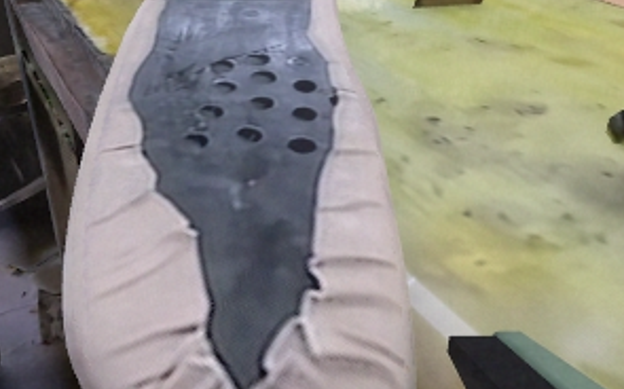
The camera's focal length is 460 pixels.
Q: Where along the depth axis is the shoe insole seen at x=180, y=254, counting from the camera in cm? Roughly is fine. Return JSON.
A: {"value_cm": 9}
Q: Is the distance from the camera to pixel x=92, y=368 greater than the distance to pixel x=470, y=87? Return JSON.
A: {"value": false}
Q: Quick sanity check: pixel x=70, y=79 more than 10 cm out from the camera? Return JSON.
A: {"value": true}
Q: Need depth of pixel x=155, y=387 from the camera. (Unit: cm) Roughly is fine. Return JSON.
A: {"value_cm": 7}
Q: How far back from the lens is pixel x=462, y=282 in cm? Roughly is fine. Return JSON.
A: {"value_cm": 13}
